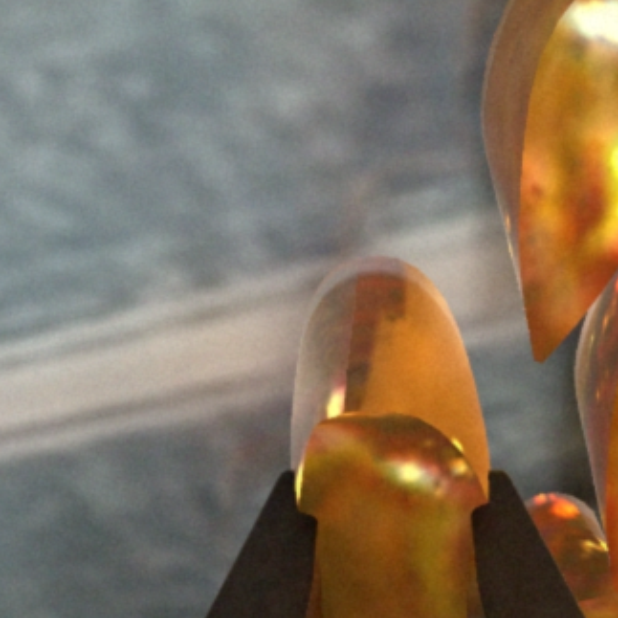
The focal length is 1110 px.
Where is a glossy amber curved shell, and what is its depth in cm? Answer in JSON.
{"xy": [385, 494], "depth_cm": 10.4}
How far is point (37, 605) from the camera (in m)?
0.19
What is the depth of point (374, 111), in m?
0.15
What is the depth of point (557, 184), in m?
0.13
